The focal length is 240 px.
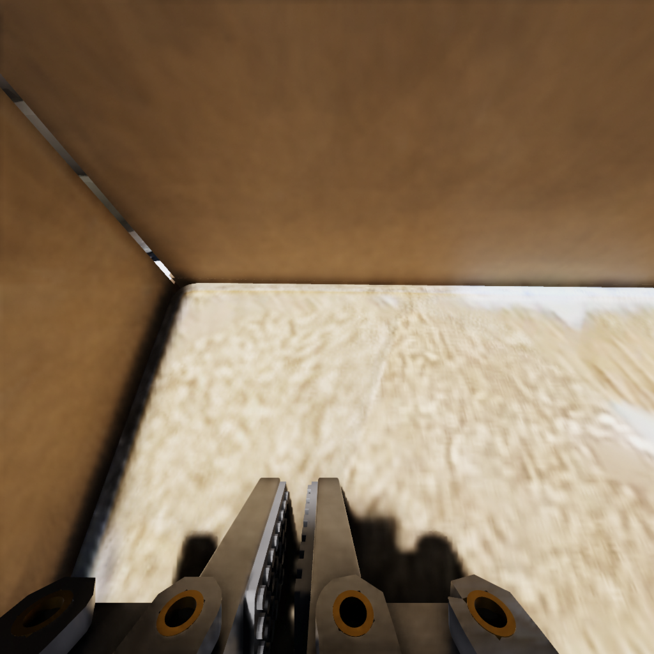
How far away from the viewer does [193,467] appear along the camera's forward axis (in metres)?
0.079

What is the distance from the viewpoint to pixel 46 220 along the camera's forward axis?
2.51 inches

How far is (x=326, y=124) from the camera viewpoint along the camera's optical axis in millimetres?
60

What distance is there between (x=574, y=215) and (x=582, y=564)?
107 mm

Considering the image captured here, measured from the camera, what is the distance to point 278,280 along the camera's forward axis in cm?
11.6

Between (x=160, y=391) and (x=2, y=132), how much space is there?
7.7 centimetres

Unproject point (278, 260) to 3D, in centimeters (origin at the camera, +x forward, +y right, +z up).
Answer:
(10.4, -2.1, 2.8)

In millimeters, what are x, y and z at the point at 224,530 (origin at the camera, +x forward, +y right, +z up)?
(71, -30, -60)

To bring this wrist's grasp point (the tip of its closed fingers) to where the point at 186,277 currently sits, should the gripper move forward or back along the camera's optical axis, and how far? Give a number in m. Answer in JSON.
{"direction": "forward", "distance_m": 0.021}

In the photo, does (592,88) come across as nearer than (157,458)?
Yes

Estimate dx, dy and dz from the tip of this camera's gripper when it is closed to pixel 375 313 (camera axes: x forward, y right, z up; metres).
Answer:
(0.011, 0.030, 0.066)

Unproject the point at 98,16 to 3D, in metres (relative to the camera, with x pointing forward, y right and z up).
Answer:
(0.046, -0.043, 0.058)

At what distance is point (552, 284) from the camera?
0.116 metres

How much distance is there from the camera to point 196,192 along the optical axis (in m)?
0.077

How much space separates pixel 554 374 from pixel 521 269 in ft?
0.150

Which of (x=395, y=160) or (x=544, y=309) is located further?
(x=544, y=309)

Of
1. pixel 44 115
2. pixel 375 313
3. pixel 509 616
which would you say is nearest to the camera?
pixel 509 616

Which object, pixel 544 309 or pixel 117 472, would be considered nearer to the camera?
pixel 117 472

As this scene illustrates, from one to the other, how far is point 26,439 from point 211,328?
0.056 metres

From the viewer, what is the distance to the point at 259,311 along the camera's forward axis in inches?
4.14

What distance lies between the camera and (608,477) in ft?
0.263

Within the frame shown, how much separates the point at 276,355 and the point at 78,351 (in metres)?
0.059

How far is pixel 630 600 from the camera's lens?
67 millimetres

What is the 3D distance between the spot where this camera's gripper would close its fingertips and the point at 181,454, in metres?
0.045

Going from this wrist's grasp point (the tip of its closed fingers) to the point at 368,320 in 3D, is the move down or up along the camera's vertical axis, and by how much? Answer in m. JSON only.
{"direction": "up", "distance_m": 0.063}

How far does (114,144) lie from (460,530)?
14.6 cm

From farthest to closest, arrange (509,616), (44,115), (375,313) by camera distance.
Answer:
(375,313), (44,115), (509,616)
